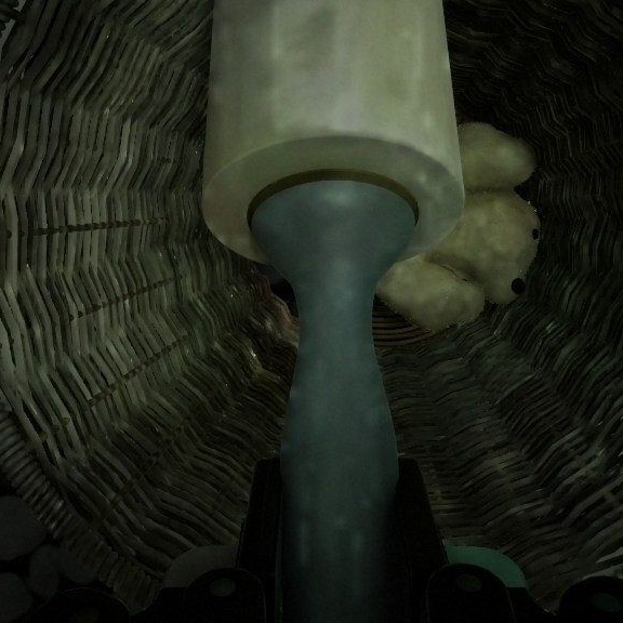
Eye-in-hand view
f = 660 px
Q: Estimate the left/right move needed to align the gripper with the wicker basket at pixel <179, 287>. Reply in plain English.
A: About 78 mm left.
Q: How far past the fingertips, in the pointing direction, is the wicker basket at pixel <179, 287>? Reply in plain English.
A: It's 213 mm.
